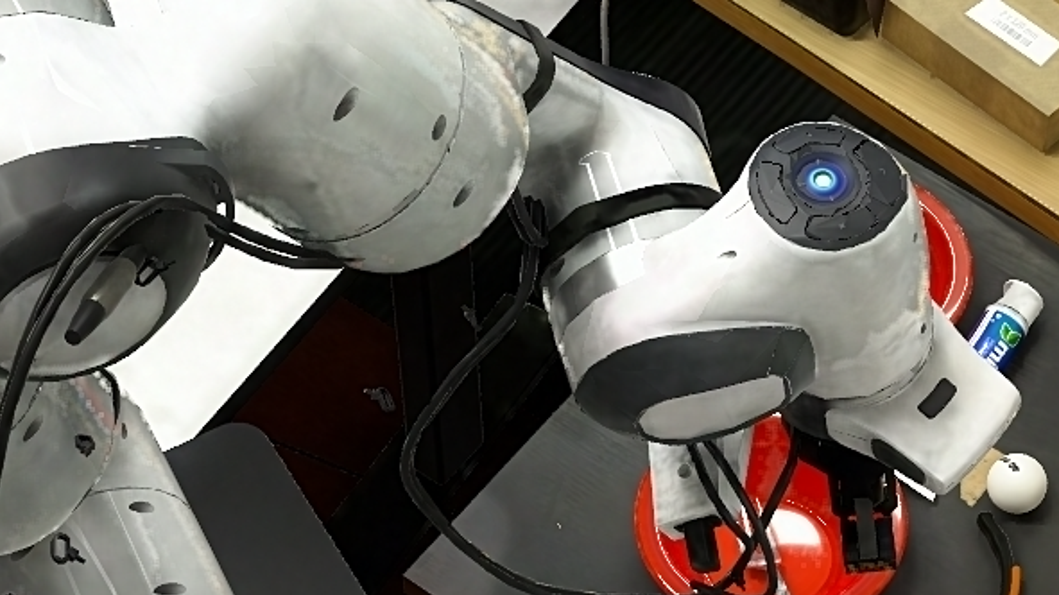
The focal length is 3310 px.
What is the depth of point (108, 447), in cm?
140.4
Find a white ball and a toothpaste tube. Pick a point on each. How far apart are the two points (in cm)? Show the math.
White ball: pixel (1025, 491), depth ≈ 219.1 cm
Toothpaste tube: pixel (988, 339), depth ≈ 226.2 cm
Gap across the image ≈ 10.3 cm
Depth gap = 226.2 - 219.1 = 7.1 cm
Distance = √(gap across the image² + depth gap²) = √(10.3² + 7.1²) = 12.5 cm
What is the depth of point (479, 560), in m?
1.67
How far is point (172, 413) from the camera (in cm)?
236.6
